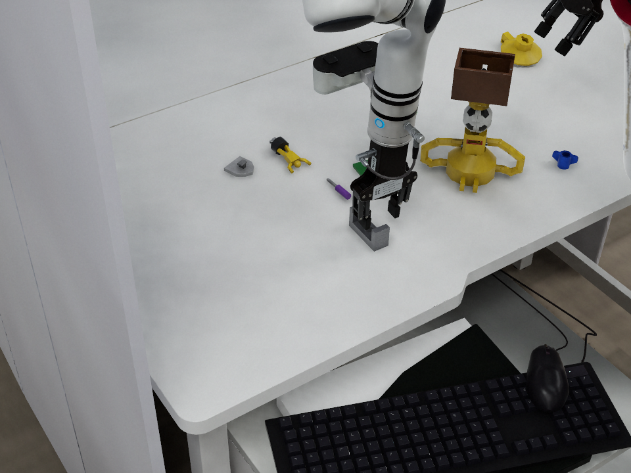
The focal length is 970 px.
Of the yellow curved segmented bar at x=430, y=163 and the lid at x=528, y=49, the one in front from the camera's view is the yellow curved segmented bar.
Of the spot at x=127, y=368 and the spot at x=298, y=420, the one in front from the camera's view is the spot at x=127, y=368.
Of the spot at x=100, y=178 and the brown box at x=470, y=72, the one in front from the camera's view is the spot at x=100, y=178.
